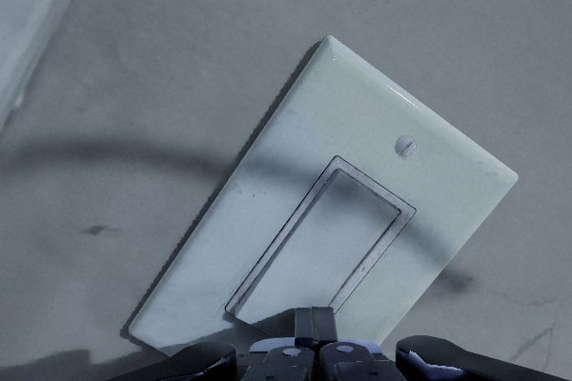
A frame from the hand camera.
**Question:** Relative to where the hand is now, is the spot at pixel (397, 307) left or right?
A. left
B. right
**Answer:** B

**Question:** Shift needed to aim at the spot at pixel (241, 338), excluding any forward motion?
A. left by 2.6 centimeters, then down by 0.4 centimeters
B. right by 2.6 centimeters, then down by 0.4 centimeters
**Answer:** A

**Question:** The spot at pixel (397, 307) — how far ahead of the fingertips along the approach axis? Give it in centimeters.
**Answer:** 0.6 centimeters

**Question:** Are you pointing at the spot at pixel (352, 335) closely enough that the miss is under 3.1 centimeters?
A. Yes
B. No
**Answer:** A

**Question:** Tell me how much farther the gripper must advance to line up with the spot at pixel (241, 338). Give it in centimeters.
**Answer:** 0.6 centimeters

